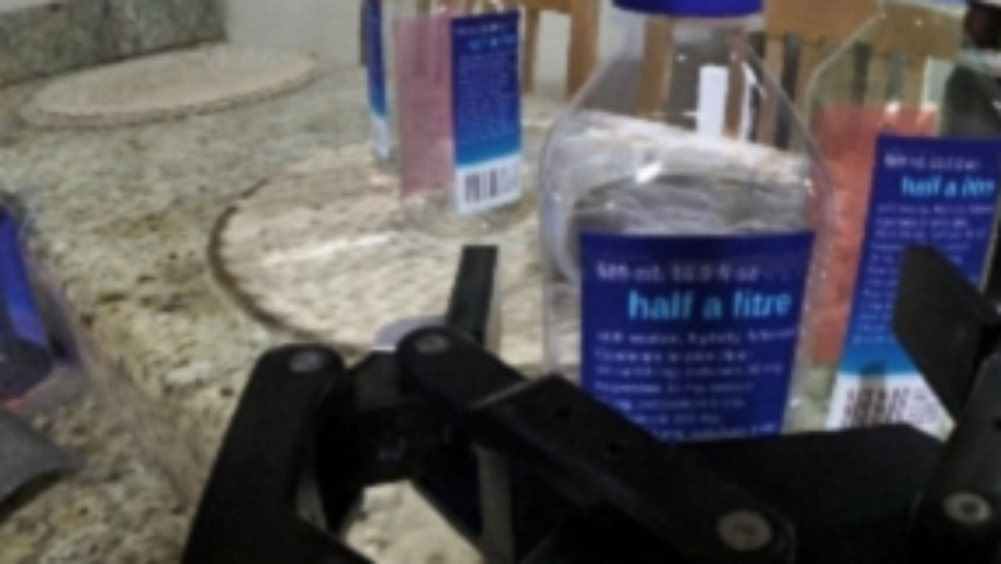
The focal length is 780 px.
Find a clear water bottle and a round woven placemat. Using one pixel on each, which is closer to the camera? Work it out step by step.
Clear water bottle: at (449, 194), depth ~ 40.6 cm
Round woven placemat: at (82, 92), depth ~ 81.0 cm
Compare the depths: 40.6 < 81.0
Answer: clear water bottle
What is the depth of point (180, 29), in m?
1.105
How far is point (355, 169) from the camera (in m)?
0.538
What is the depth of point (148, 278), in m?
0.384
